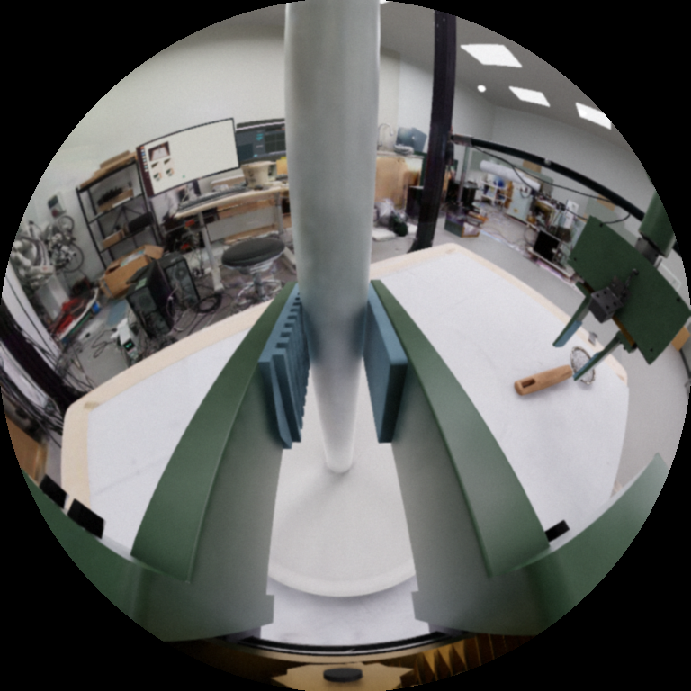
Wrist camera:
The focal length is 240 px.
### What's the range from the camera to the point at (186, 390), in inches?
9.5

### Need to know the nearer one: the point at (488, 388) or the point at (494, 316).
point at (488, 388)

### Ranking the point at (442, 147) and the point at (533, 386) by distance from the camera, which comes out farther?
point at (442, 147)

